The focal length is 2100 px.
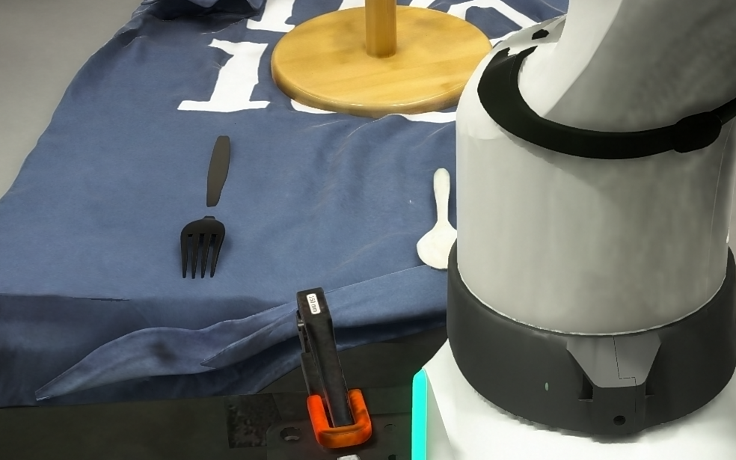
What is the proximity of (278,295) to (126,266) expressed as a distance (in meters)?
0.103

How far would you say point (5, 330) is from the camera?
1315 millimetres

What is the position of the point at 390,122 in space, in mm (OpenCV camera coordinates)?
(15, -75, 1468)

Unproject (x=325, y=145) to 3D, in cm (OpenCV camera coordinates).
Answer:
(-2.9, -5.8, 145.1)

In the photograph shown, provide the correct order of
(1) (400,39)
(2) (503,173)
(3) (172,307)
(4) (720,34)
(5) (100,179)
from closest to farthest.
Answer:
(4) (720,34)
(2) (503,173)
(3) (172,307)
(5) (100,179)
(1) (400,39)

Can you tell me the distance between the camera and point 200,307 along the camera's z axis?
1.292 meters

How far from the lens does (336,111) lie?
148.6cm

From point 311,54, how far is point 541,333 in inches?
29.65

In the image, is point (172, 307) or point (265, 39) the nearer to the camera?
point (172, 307)

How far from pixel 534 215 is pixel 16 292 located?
584 mm

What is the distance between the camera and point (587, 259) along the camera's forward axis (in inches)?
31.41

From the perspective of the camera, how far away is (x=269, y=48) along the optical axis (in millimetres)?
1583

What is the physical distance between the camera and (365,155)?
1.439 meters

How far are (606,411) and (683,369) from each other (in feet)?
0.122

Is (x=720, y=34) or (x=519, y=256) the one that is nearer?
(x=720, y=34)

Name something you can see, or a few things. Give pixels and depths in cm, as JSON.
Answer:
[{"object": "wooden mug tree", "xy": [339, 55], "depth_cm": 154.2}, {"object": "white plastic spoon", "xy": [442, 241], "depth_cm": 131.4}, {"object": "black plastic fork", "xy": [205, 227], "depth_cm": 134.2}]

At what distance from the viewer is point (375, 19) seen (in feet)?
4.986

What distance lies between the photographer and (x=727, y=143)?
791 millimetres
